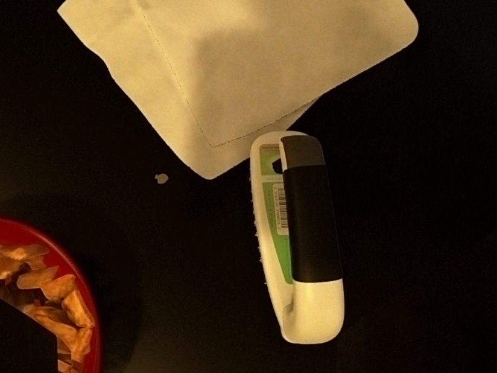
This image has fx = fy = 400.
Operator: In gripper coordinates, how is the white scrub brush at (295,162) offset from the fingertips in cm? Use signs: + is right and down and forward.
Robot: [4.2, -3.0, 8.9]
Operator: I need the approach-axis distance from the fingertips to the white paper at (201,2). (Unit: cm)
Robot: 20.5
